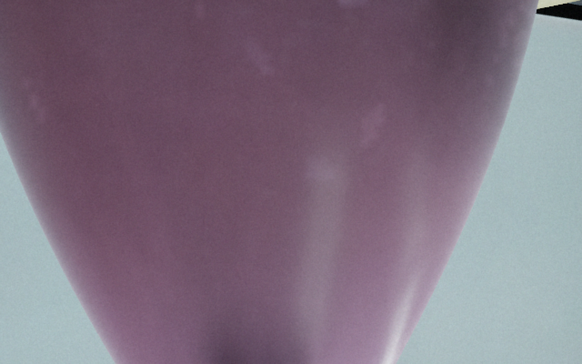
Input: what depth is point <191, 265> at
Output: 0.067m
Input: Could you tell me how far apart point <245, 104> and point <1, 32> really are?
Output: 0.026m
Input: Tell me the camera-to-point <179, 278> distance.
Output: 0.068m
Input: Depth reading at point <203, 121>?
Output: 0.061m
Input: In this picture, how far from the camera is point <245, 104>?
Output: 0.061m
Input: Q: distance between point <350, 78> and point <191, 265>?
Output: 0.024m
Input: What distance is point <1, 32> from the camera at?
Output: 0.067m
